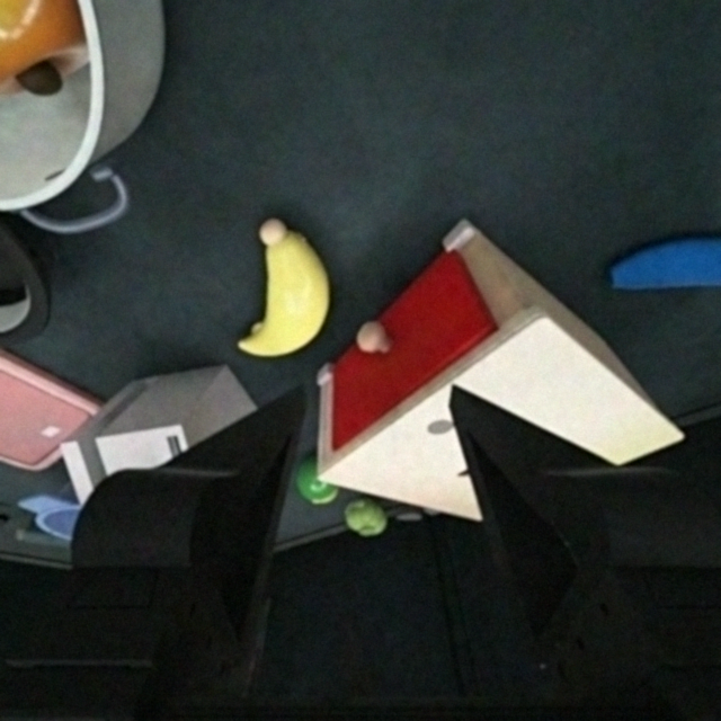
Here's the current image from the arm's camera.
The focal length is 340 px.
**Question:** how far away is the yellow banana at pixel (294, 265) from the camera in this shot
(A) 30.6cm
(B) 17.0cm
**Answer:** (B)

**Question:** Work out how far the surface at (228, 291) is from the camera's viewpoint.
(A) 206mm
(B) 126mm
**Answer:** (A)

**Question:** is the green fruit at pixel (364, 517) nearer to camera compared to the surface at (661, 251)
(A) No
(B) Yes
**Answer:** (A)

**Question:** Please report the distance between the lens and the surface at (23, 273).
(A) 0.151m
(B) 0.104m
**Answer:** (A)

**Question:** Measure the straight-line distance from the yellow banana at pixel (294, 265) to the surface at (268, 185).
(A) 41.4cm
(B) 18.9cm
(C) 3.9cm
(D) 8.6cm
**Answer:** (C)

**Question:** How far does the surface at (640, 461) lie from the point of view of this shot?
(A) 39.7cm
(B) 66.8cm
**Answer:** (A)

